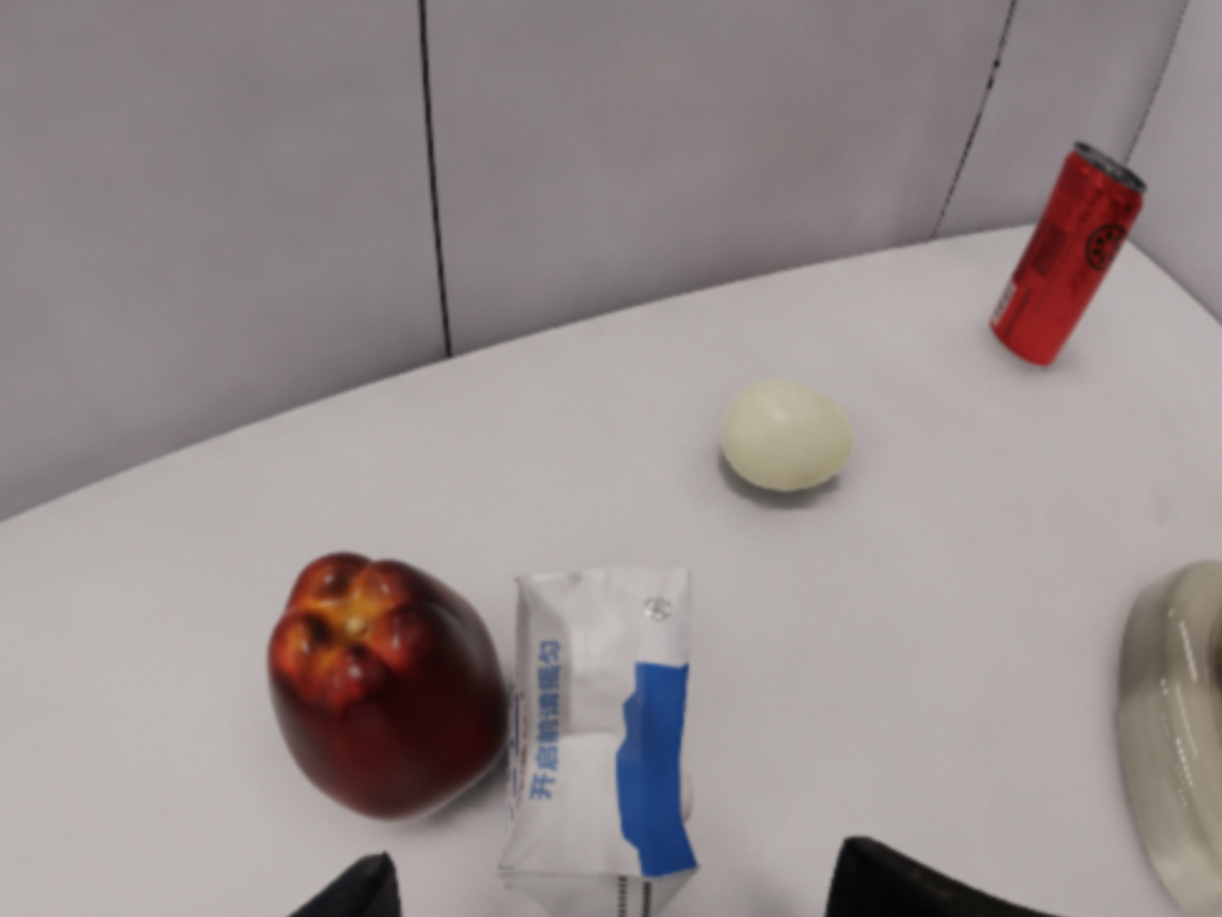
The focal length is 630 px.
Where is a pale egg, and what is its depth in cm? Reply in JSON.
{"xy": [785, 437], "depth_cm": 24.0}
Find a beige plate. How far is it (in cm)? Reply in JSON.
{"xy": [1168, 687], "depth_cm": 17.3}
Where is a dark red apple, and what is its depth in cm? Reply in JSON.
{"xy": [394, 680], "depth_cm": 14.0}
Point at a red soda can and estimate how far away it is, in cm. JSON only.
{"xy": [1062, 246], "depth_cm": 27.9}
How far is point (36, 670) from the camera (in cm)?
20.1
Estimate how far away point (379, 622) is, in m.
0.15
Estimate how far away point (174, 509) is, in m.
0.26
